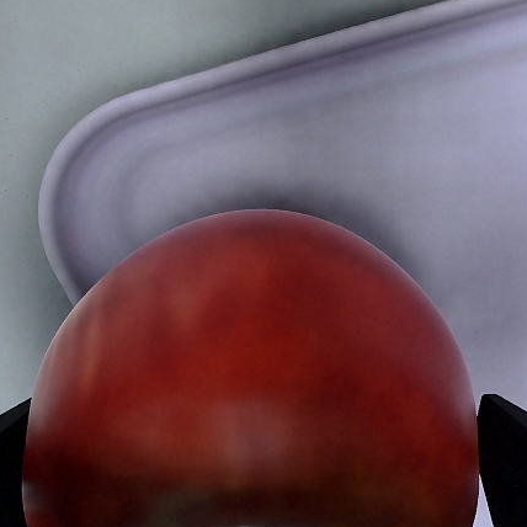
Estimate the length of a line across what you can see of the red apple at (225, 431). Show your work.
Real span ≈ 6.9 cm
Edges: (22, 468), (472, 387)
Span in the image = sqrt((472 - 22)^2 + (468 - 387)^2) = 457 px
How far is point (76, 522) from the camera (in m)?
0.07
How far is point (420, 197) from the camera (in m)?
0.13
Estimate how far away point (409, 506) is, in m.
0.07
